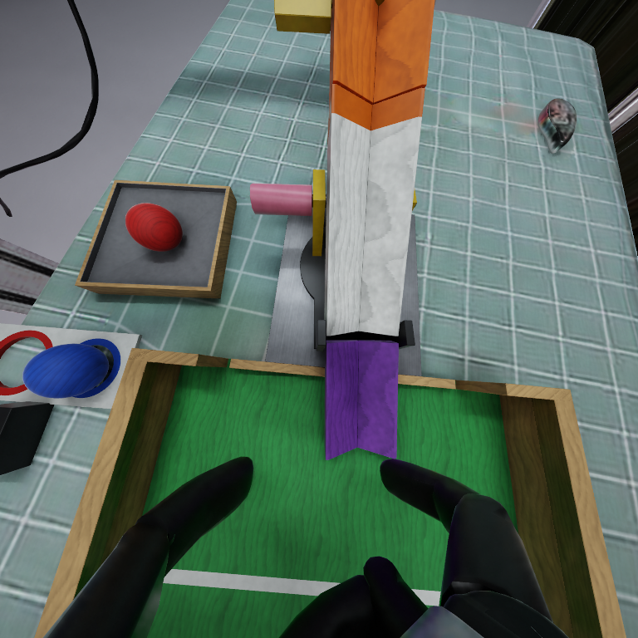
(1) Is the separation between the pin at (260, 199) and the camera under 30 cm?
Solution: Yes.
